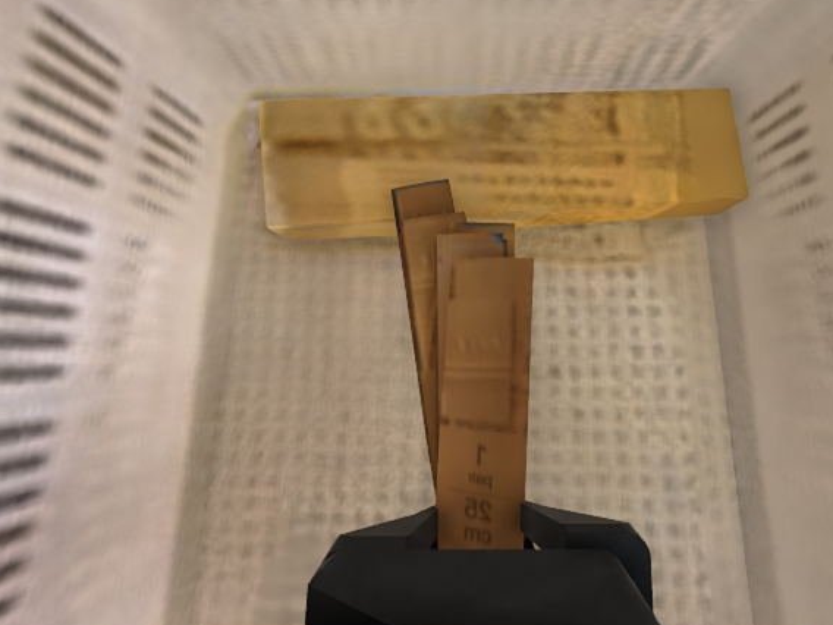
(1) How far does the hand have to reach forward to get level with the yellowish rectangular package located at (406, 141)?
A: 163 mm B: 47 mm C: 25 mm D: 87 mm
Solution: C
(2) Is the yellowish rectangular package located at (406, 141) further left than the gripper is?
A: Yes B: No
Solution: A
